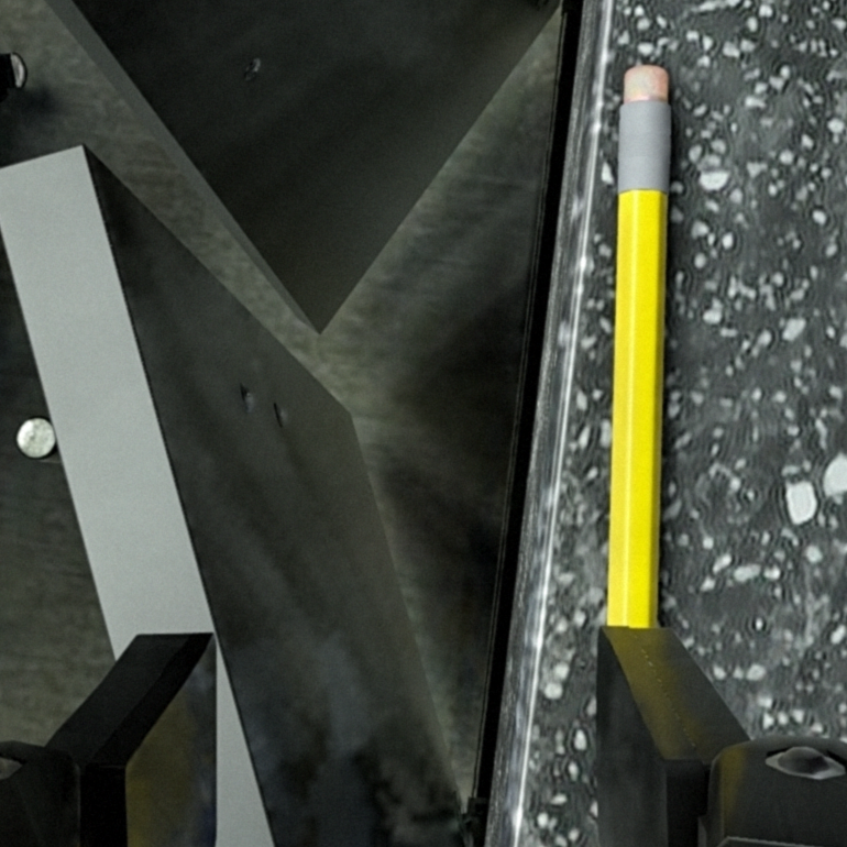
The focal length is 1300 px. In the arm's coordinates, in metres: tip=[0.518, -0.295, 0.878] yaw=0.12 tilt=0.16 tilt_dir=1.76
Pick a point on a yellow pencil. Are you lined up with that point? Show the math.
Yellow pencil: at (648, 138)
Spot straight below the gripper: (434, 523)
Gap right in the picture ≈ 0.034 m
Gap up in the picture ≈ 0.075 m
Picture right, in the arm's axes = (cos(yaw), sin(yaw)) = (cos(0.12), sin(0.12)) = (0.993, 0.120)
Picture up, in the arm's axes = (-sin(yaw), cos(yaw)) = (-0.120, 0.993)
Move = gap right × picture right + gap up × picture up = 0.034 × (0.993, 0.120) + 0.075 × (-0.120, 0.993) = (0.025, 0.079) m
Goal = tip + move = (0.518, -0.295) + (0.025, 0.079) = (0.543, -0.216) m
Length of the move = √(0.025² + 0.079²) = 0.083 m
Lined up (within 0.02 m)? 0.083 ≥ 0.02, so no
